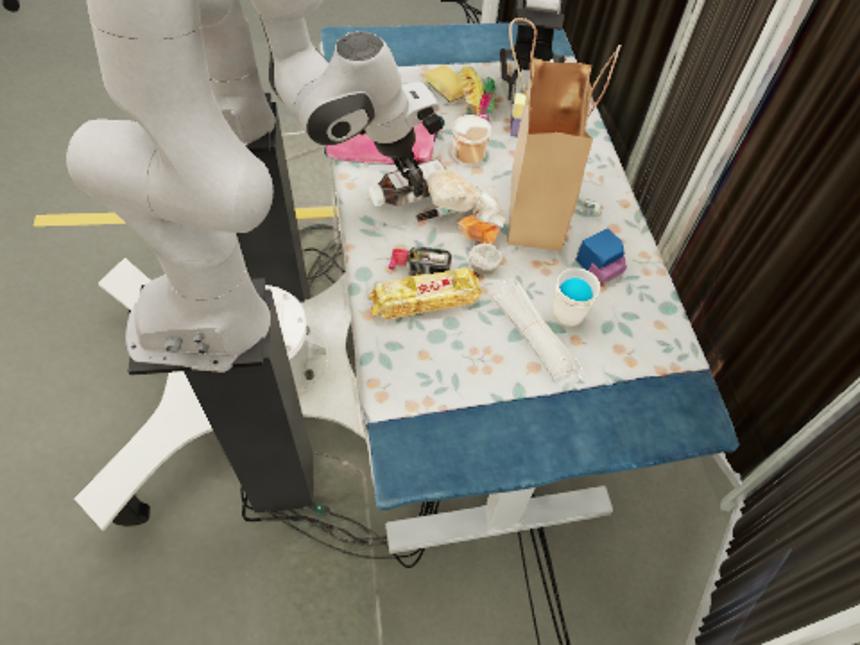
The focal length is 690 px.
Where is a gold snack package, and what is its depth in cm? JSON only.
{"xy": [448, 292], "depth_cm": 118.8}
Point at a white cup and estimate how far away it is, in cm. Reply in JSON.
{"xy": [565, 314], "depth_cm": 119.2}
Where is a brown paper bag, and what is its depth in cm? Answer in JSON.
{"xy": [554, 94], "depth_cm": 127.4}
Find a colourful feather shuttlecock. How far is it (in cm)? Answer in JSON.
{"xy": [472, 79], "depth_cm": 152.5}
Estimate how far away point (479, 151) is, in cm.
140.4
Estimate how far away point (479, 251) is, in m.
1.269
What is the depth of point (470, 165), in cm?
142.7
